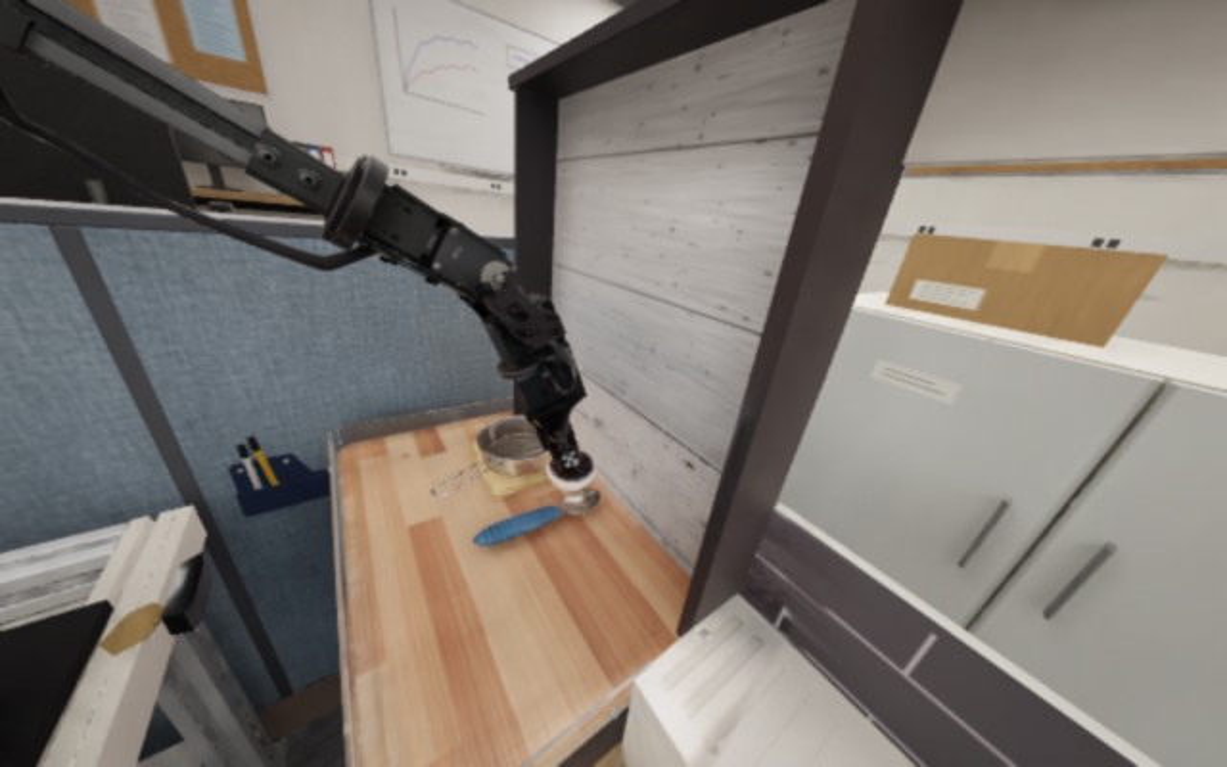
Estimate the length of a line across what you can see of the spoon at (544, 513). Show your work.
Physical size ≈ 13.9 cm
Endpoints: (473, 539), (601, 494)
Apparent size = √((601 − 473)² + (539 − 494)²) = 136 px
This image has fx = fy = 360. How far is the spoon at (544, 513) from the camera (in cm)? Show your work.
Depth = focal length × physical size / apparent size = 360 × 13.9 / 136 = 36.8 cm
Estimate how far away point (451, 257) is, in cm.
20.7
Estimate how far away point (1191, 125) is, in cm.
11.5
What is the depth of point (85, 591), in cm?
30.5
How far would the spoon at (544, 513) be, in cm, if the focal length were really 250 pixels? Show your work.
Depth = focal length × physical size / apparent size = 250 × 13.9 / 136 = 25.6 cm
